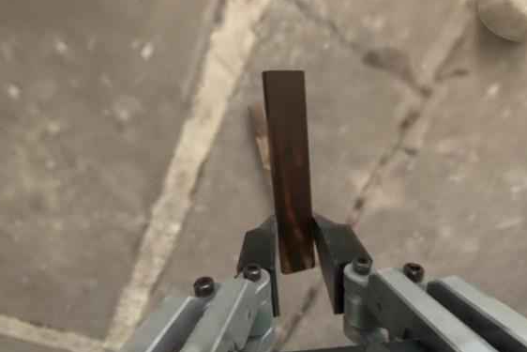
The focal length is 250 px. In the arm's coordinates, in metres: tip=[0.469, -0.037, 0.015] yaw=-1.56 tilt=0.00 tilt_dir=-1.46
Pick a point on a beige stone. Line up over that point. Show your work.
Beige stone: at (521, 9)
Going straight down, the gripper lands at: (287, 184)
Offset right in the image: about 0.156 m
Offset up in the image: about 0.109 m
Image right, in the arm's axes = (cos(yaw), sin(yaw)) = (cos(-1.56), sin(-1.56)) = (0.011, -1.000)
Image up, in the arm's axes = (-sin(yaw), cos(yaw)) = (1.000, 0.011)
Move = offset right * image right + offset up * image up = 0.156 * (0.011, -1.000) + 0.109 * (1.000, 0.011) = (0.111, -0.155) m
Goal = tip + move = (0.469, -0.037) + (0.111, -0.155) = (0.580, -0.192) m
Length of the move = sqrt(0.111^2 + (-0.155)^2) = 0.191 m
Already lined up (within 0.02 m)? 0.191 >= 0.02, so no
